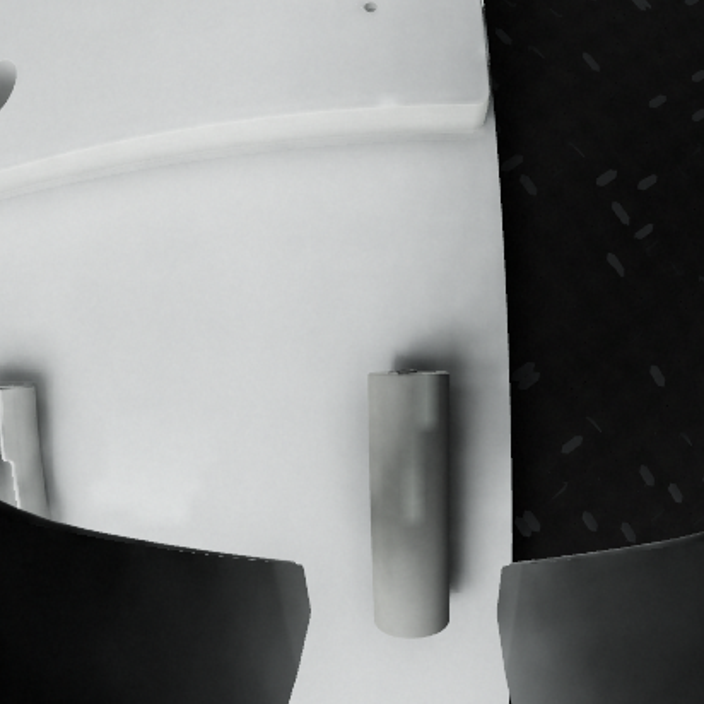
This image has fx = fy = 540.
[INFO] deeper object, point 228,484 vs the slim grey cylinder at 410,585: Point 228,484
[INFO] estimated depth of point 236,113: 9.7 centimetres
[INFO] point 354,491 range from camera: 10.8 centimetres
